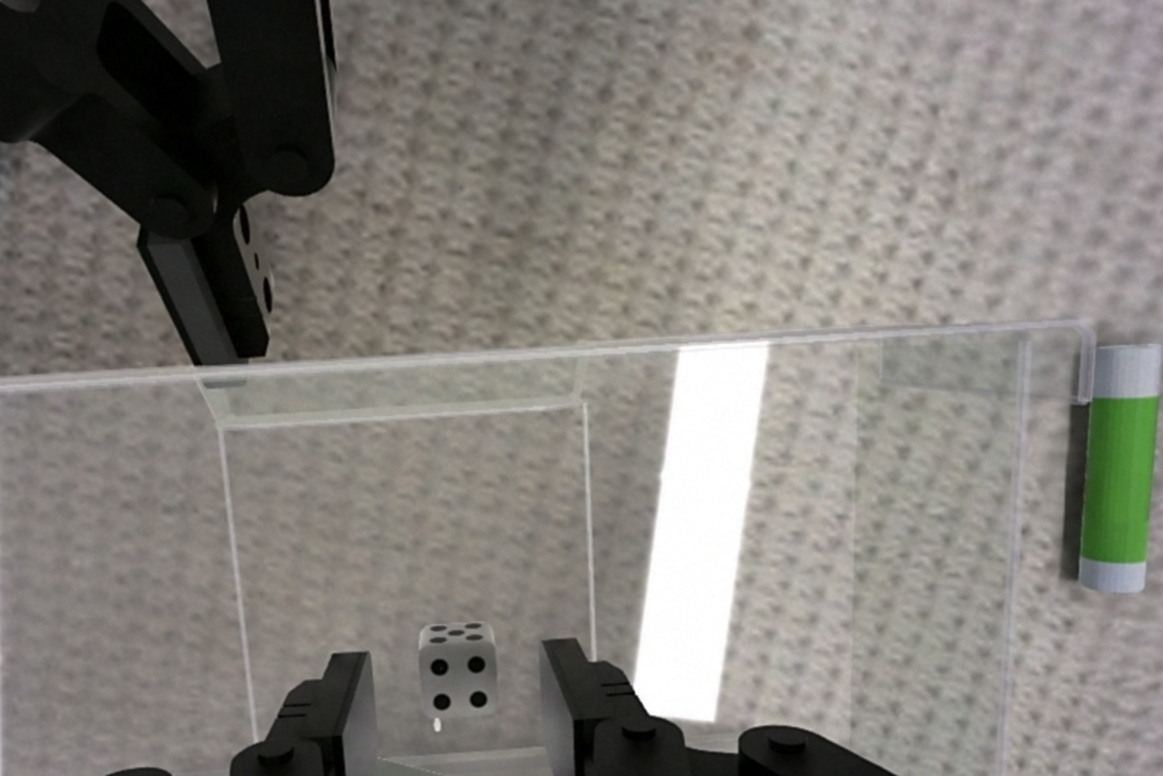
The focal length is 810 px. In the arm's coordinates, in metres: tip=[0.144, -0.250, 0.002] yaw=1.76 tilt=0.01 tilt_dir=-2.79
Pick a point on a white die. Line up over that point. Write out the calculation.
White die: pixel (468, 662)
Spot straight below the gripper: (457, 680)
Error right in the picture ≈ 0.003 m
Error up in the picture ≈ 0.004 m
Picture right, in the arm's axes = (cos(yaw), sin(yaw)) = (cos(1.76), sin(1.76)) = (-0.188, 0.982)
Picture up, in the arm's axes = (-sin(yaw), cos(yaw)) = (-0.982, -0.188)
Move = error right × picture right + error up × picture up = 0.003 × (-0.188, 0.982) + 0.004 × (-0.982, -0.188) = (-0.004, 0.002) m
New position = tip + move = (0.144, -0.250) + (-0.004, 0.002) = (0.140, -0.248) m
Distance to move = √((-0.004)² + 0.002²) = 0.004 m
Lined up before moving (within 0.02 m)? 0.004 < 0.02, so yes
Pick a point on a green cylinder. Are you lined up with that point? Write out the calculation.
Green cylinder: pixel (1107, 460)
Spot straight below the gripper: (457, 680)
Error right in the picture ≈ 0.191 m
Error up in the picture ≈ 0.025 m
Picture right, in the arm's axes = (cos(yaw), sin(yaw)) = (cos(1.76), sin(1.76)) = (-0.188, 0.982)
Picture up, in the arm's axes = (-sin(yaw), cos(yaw)) = (-0.982, -0.188)
Move = error right × picture right + error up × picture up = 0.191 × (-0.188, 0.982) + 0.025 × (-0.982, -0.188) = (-0.060, 0.183) m
New position = tip + move = (0.144, -0.250) + (-0.060, 0.183) = (0.084, -0.067) m
Distance to move = √((-0.060)² + 0.183²) = 0.193 m
Lined up (within 0.02 m)? 0.193 ≥ 0.02, so no
